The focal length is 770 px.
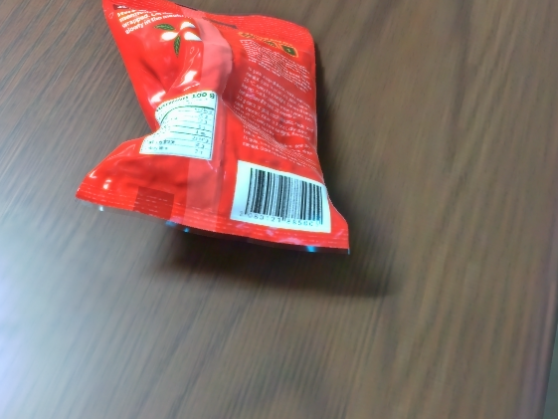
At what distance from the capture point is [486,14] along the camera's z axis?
1.425 feet

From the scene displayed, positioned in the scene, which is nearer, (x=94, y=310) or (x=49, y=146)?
(x=94, y=310)

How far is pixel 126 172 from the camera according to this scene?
30.6 centimetres

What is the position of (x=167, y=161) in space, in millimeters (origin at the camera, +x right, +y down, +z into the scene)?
(-44, -19, 301)

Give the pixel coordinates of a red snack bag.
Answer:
(225, 75)

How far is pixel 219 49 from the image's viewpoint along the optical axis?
1.085ft

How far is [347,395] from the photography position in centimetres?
31.6

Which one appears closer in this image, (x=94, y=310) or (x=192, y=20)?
(x=94, y=310)

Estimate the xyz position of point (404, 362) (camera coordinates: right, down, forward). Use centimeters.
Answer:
(5.3, 6.5, 32.6)

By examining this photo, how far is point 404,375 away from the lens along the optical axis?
0.323m

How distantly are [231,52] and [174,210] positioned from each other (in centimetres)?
7.8

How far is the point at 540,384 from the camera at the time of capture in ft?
1.072

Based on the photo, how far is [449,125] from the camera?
39.2cm

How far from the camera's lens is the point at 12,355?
311 mm

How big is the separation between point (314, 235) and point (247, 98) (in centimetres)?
7.0

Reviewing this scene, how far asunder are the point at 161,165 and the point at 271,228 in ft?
0.165

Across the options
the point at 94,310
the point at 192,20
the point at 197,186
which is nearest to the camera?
the point at 197,186

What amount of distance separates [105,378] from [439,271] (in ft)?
0.504
